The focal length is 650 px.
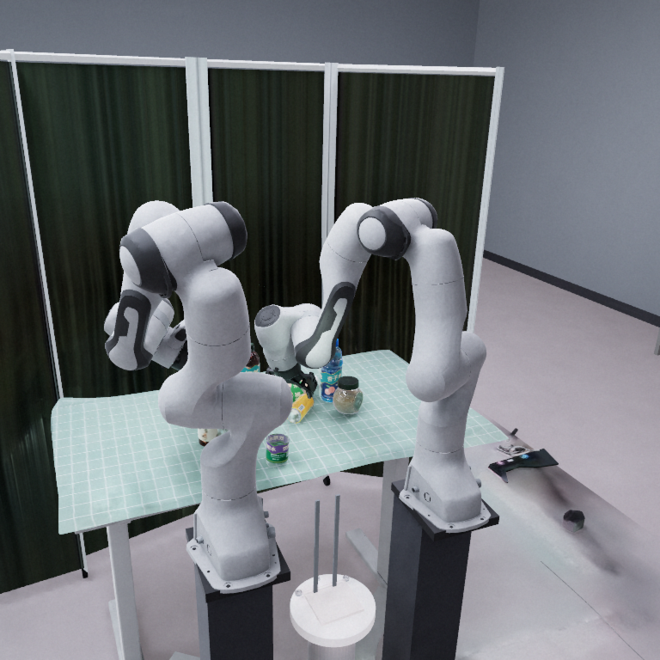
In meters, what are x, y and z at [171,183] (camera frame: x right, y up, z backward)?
(-0.519, 0.480, -2.116)

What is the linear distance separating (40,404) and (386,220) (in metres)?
1.32

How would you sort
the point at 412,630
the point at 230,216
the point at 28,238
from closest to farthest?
the point at 230,216, the point at 412,630, the point at 28,238

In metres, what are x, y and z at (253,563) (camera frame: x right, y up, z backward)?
(-0.149, -0.453, -1.256)

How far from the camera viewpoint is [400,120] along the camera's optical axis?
7.589 feet

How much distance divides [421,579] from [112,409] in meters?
1.01

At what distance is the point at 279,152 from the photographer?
7.456ft

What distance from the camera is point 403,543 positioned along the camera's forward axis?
1591mm

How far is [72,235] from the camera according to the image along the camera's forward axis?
1973 mm

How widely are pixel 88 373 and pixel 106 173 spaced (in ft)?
2.15

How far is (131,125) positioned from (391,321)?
1.21m

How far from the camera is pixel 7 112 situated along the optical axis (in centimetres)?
171.7

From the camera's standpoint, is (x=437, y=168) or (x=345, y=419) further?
(x=437, y=168)

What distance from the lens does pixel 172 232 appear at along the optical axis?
1033 millimetres

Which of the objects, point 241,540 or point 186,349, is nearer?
point 241,540

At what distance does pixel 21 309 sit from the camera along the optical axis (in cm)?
190.2

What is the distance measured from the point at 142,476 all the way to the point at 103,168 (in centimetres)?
95.6

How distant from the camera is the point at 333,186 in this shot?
2.43 metres

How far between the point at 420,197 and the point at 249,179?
63.3 centimetres

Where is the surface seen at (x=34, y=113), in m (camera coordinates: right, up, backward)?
(-0.826, 0.607, -1.809)

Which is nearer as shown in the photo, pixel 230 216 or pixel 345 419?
pixel 230 216

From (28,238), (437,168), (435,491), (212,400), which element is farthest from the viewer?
(437,168)

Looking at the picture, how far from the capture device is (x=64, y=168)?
1.90 metres
